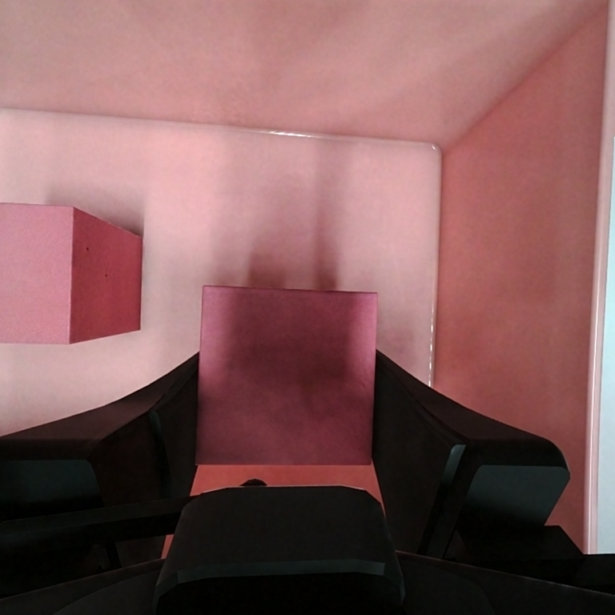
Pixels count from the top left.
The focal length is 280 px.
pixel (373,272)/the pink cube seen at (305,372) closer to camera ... the pink cube seen at (305,372)
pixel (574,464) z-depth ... 10 cm
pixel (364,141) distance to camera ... 19 cm
